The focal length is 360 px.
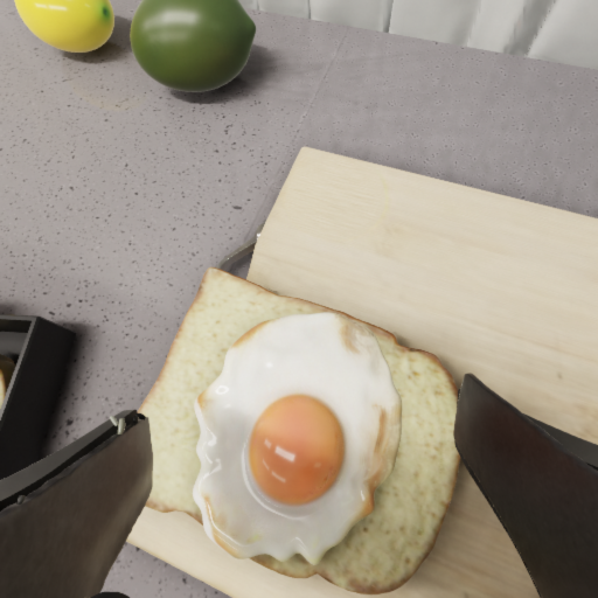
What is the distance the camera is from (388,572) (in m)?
0.134

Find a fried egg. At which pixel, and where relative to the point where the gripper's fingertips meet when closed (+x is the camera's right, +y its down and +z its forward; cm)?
(310, 471), offset (0.3, 2.2, 1.5)

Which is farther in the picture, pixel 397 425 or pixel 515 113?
pixel 515 113

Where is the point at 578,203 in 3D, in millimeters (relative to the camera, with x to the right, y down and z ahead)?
(173, -59, 224)

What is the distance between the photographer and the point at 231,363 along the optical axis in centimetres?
15.9

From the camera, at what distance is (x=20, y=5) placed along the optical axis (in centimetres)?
27.0

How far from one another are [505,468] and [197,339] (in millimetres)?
132

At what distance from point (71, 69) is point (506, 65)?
34.8cm

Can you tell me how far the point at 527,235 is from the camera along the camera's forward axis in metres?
0.199

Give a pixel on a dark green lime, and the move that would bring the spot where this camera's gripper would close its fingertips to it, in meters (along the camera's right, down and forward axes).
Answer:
[215, 51], offset (-0.056, -0.204, 0.119)

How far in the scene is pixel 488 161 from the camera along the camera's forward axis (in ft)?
0.786

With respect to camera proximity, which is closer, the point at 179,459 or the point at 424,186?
the point at 179,459

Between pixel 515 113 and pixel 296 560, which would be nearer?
pixel 296 560

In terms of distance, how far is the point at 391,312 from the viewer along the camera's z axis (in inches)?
7.42

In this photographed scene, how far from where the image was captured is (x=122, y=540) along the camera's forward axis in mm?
101

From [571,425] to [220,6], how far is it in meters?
0.304

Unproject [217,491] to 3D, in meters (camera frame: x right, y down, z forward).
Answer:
(-0.032, 0.075, 0.141)

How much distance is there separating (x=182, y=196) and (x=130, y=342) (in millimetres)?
104

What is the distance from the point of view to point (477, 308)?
0.186 metres
